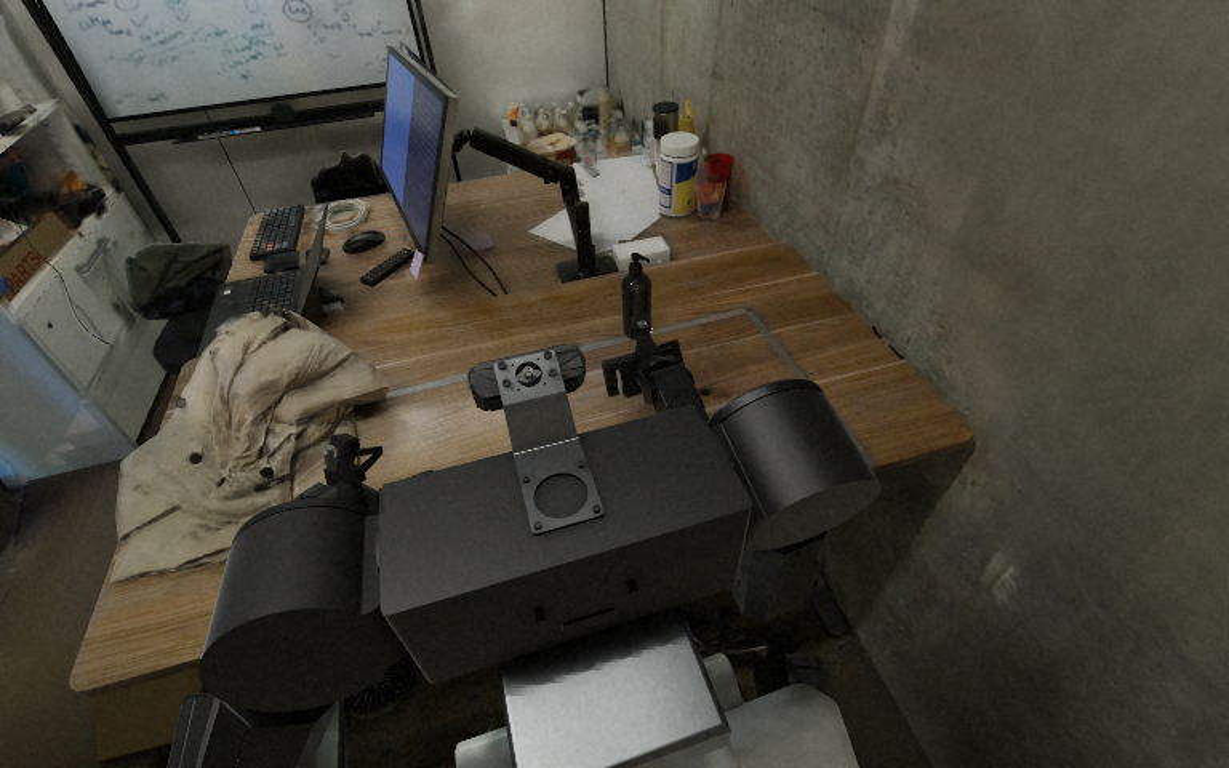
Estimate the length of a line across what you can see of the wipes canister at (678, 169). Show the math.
Actual size ≈ 23.1 cm
Opposite edges: (677, 215), (680, 131)
Size in pixels = √((680 - 677)² + (215 - 131)²) = 84 px
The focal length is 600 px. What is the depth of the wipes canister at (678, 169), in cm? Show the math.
Distance from the camera = focal length · actual size / size in pixels = 600 · 23.1 / 84 = 165.0 cm
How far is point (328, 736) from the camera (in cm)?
153.4
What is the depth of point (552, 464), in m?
0.457
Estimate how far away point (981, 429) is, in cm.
108.1
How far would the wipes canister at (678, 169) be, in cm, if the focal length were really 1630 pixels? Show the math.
Distance from the camera = focal length · actual size / size in pixels = 1630 · 23.1 / 84 = 448.2 cm
